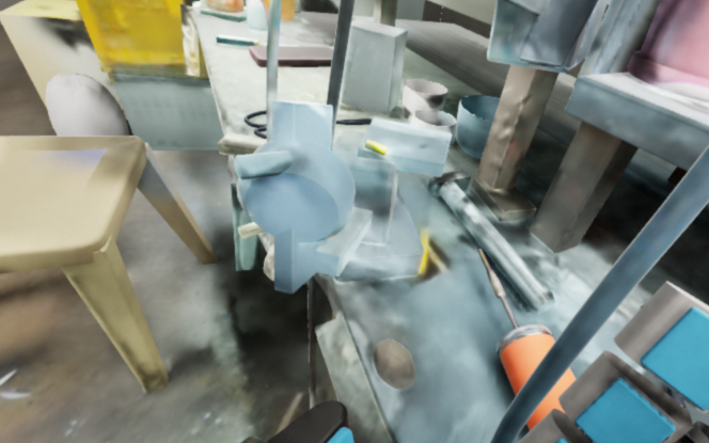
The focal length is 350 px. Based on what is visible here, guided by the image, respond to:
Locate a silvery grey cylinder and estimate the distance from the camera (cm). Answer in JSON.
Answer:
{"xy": [526, 286], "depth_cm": 25.5}

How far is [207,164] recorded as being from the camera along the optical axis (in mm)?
1517

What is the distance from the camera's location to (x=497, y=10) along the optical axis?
0.647ft

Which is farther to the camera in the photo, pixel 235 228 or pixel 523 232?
pixel 235 228

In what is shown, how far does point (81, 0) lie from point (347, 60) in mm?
1143

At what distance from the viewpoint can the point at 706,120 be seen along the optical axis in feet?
0.430

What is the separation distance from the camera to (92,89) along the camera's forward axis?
4.828ft

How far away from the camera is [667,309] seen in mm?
84

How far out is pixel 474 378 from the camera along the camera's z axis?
0.706 feet

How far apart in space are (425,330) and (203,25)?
0.859 m

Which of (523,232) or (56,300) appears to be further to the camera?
(56,300)

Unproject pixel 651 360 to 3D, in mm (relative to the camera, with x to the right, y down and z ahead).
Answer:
(86, 40, 84)

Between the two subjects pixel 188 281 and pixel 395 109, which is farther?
pixel 188 281

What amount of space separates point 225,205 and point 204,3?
62.1 cm

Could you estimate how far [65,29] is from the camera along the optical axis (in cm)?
153.1

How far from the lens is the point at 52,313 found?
0.968 metres

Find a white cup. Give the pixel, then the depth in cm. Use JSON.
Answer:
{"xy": [432, 98], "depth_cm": 48.9}

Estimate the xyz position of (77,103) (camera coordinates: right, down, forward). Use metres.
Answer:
(-0.928, -0.409, 1.435)

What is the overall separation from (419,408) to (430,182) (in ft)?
0.777
